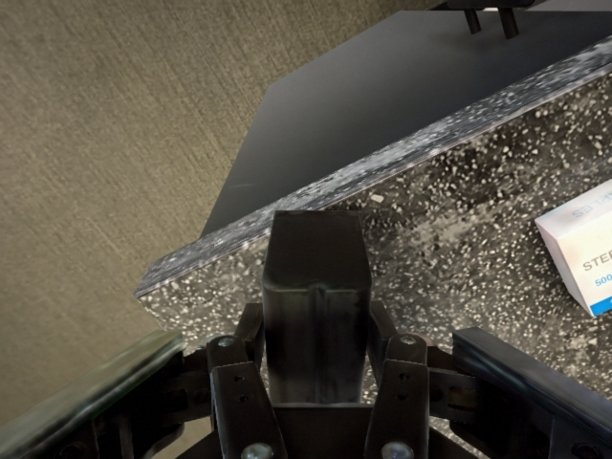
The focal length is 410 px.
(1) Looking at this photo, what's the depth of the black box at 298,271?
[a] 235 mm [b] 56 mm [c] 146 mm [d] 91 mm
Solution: c
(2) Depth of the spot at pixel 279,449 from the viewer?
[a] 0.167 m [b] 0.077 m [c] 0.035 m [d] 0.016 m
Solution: b
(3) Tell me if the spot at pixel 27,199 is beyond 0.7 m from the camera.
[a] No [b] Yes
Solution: b
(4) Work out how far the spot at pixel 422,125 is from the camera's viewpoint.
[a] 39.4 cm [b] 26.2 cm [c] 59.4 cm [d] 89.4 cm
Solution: b
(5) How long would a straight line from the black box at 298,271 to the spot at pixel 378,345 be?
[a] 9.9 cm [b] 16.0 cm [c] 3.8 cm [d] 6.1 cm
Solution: c
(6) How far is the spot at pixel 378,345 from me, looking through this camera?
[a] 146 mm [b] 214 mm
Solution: a
